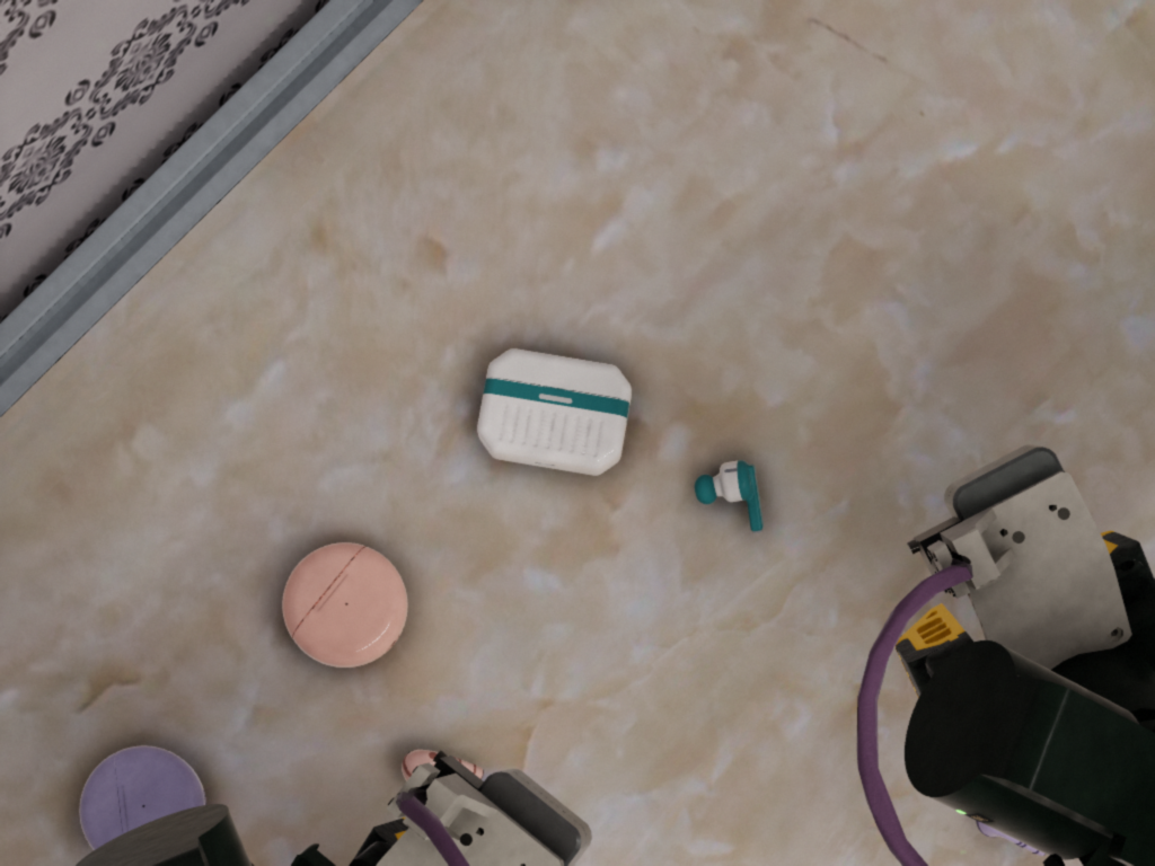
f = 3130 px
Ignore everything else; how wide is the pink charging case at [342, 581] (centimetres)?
5
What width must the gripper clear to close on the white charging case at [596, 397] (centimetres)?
6
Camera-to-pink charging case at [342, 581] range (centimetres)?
128
